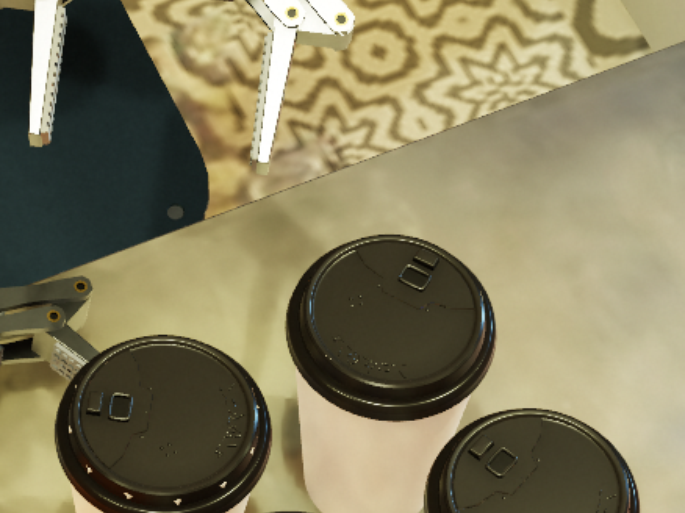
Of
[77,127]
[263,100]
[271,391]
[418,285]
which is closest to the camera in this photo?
[263,100]

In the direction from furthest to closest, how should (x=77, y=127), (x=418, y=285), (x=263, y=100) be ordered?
1. (x=77, y=127)
2. (x=418, y=285)
3. (x=263, y=100)

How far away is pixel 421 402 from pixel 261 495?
15.3 cm

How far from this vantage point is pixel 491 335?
1.54m

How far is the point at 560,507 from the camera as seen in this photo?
1485 millimetres

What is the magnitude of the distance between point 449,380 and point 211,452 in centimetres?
10.9

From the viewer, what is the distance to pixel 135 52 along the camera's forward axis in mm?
2436

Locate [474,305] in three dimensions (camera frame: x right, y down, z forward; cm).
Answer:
(5.7, 2.1, 153.6)

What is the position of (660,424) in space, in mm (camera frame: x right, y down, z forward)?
(151, 80, 1679)

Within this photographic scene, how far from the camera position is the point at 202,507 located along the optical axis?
1.48 meters

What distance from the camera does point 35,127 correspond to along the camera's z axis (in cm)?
143.6

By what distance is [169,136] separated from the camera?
2400mm

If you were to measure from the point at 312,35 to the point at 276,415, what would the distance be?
0.886ft

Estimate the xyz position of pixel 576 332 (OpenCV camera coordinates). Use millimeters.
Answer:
(112, 36, 1704)

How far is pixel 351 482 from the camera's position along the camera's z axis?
62.65 inches

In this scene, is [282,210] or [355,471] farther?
[282,210]

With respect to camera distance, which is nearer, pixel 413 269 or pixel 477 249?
pixel 413 269

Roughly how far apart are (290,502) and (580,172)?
23.8 centimetres

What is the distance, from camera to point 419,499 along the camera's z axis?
1625 millimetres

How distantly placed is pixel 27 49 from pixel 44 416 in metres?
0.81

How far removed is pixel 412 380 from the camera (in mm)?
1513

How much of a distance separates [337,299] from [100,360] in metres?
0.11
